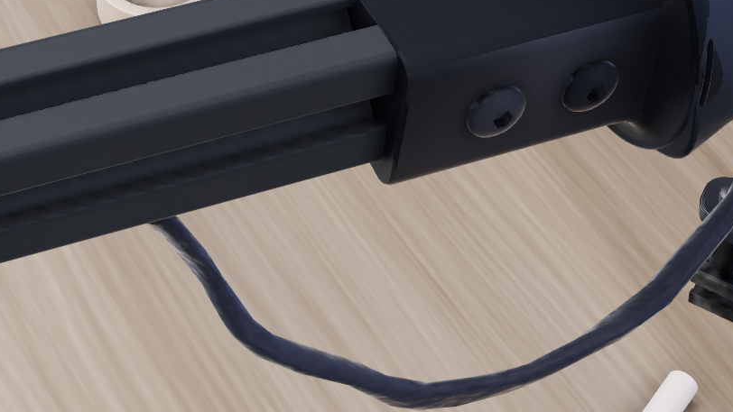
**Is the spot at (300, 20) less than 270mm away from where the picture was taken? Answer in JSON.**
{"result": false}

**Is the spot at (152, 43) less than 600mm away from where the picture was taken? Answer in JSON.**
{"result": true}

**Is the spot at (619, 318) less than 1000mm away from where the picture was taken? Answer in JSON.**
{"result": true}

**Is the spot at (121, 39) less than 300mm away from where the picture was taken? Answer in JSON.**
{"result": false}

